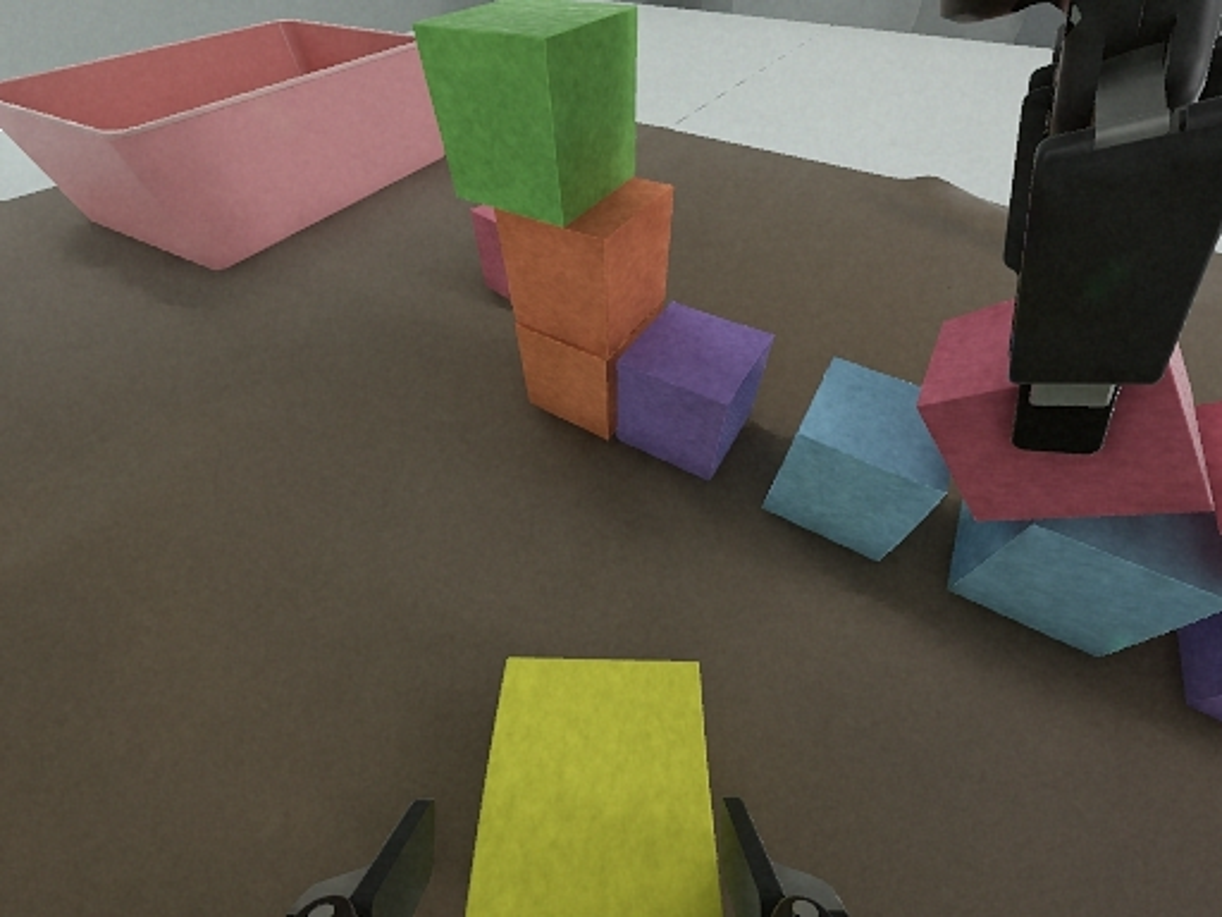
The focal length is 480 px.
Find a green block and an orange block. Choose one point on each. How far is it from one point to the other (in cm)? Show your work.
Green block: pixel (540, 106), depth ≈ 17.1 cm
Orange block: pixel (600, 261), depth ≈ 20.5 cm
Offset in the image plane ≈ 4.6 cm
Depth offset = 20.5 − 17.1 = 3.4 cm
Straight-line distance = √(offset in the image plane² + depth offset²) = √(4.6² + 3.4²) = 5.7 cm
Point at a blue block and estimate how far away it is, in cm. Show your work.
Position in the image: (831, 474)
Opposite edges: (834, 541), (910, 382)
Size in the image = √((910 − 834)² + (541 − 382)²) = 176 px
Real size ≈ 8.5 cm
Distance from the camera = focal length × real size / size in the image = 480 × 8.5 / 176 = 23.2 cm
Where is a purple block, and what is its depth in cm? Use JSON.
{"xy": [662, 376], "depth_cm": 23.6}
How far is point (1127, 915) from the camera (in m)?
0.16
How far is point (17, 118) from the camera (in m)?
0.38
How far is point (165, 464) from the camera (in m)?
0.28
